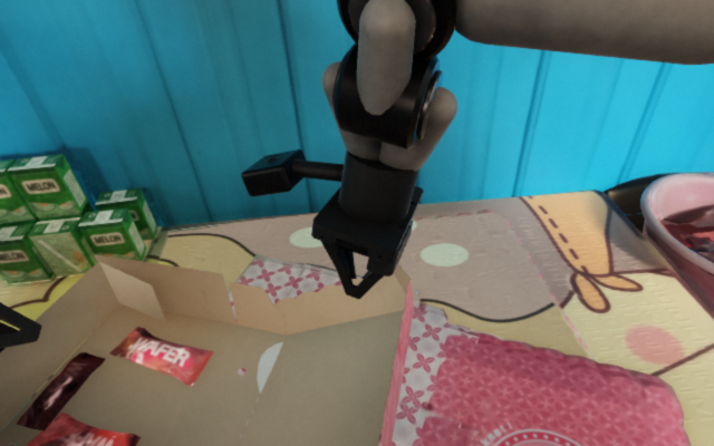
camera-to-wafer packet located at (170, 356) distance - 0.423m.
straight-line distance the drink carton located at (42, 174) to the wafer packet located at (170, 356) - 0.264m.
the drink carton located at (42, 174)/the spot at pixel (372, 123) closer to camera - The spot at pixel (372, 123).
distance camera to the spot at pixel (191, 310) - 0.473m.
